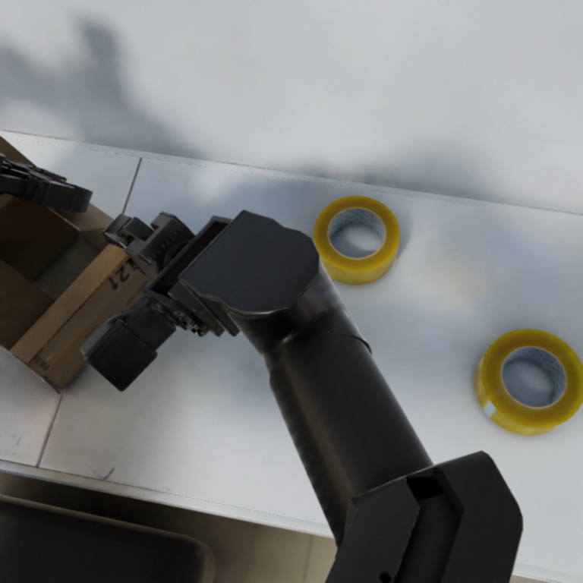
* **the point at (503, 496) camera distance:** 0.352 m.
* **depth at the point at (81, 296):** 0.769 m.
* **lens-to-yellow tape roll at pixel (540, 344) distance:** 0.895 m.
